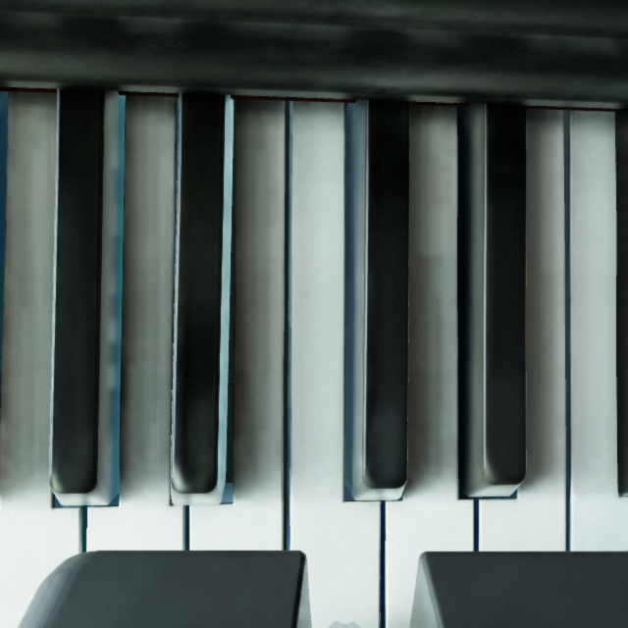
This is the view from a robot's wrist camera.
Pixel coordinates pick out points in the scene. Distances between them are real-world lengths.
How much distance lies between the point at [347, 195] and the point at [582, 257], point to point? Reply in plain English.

Around 62 mm, point to point.

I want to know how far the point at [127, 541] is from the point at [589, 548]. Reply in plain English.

~113 mm

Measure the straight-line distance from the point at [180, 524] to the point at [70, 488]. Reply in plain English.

Close to 28 mm.

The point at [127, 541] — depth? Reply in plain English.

Roughly 153 mm.

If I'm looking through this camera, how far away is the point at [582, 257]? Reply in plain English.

164 mm.

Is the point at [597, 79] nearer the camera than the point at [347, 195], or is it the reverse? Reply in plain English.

Should be the point at [597, 79].

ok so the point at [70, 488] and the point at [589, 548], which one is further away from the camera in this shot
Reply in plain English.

The point at [589, 548] is the more distant one.

